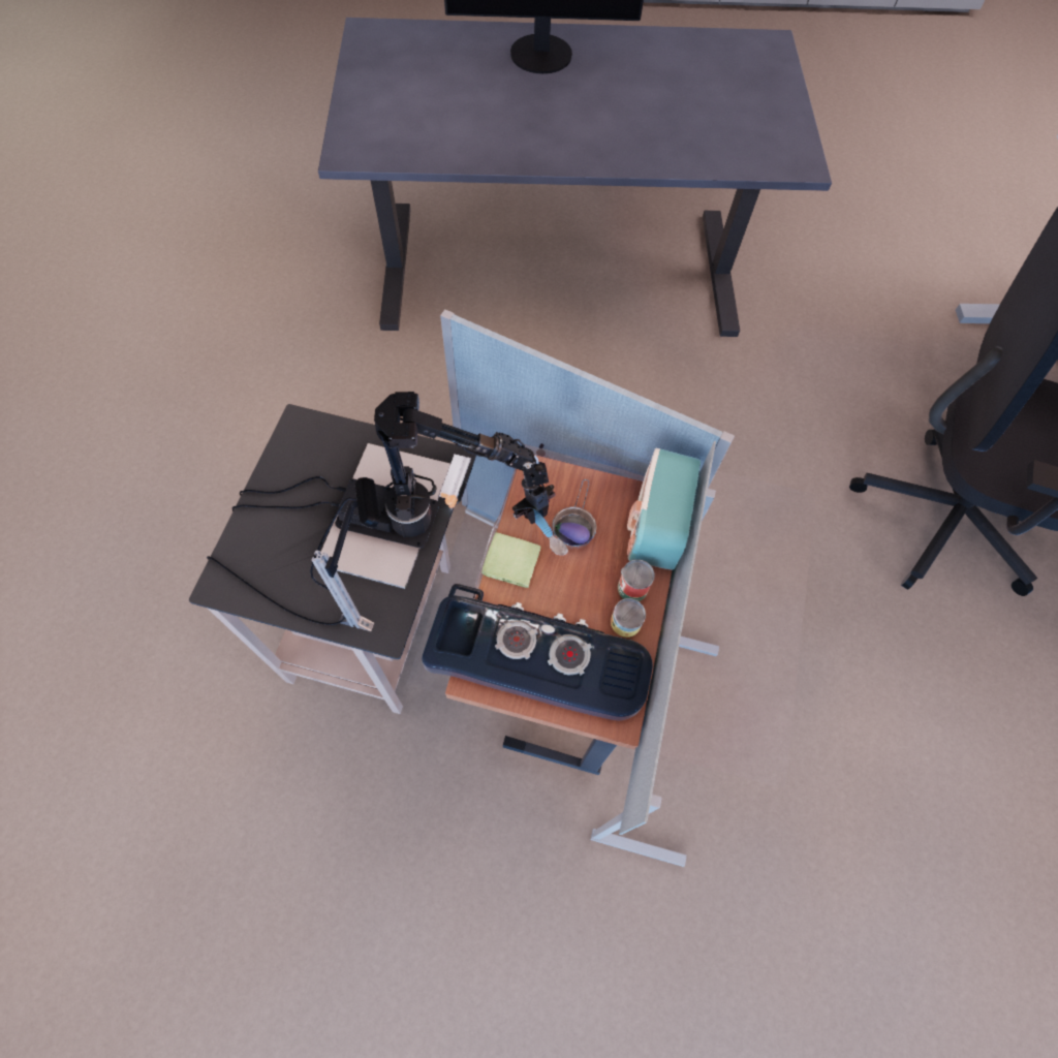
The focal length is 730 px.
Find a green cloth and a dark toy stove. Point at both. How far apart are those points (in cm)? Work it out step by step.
Green cloth: pixel (508, 552), depth ≈ 160.7 cm
Dark toy stove: pixel (478, 639), depth ≈ 148.0 cm
Gap across the image ≈ 18.0 cm
Depth gap = 160.7 - 148.0 = 12.7 cm
Straight-line distance = √(gap across the image² + depth gap²) = √(18.0² + 12.7²) = 22.0 cm
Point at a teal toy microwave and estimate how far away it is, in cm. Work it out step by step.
Position in the image: (668, 491)
Opposite edges: (634, 502), (692, 516)
Size in pixels = √((692 - 634)² + (516 - 502)²) = 60 px
Actual size ≈ 12.3 cm
Depth = focal length × actual size / size in pixels = 730 × 12.3 / 60 = 149.7 cm
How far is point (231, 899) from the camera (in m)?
1.94
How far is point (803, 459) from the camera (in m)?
2.59
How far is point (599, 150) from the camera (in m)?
2.19
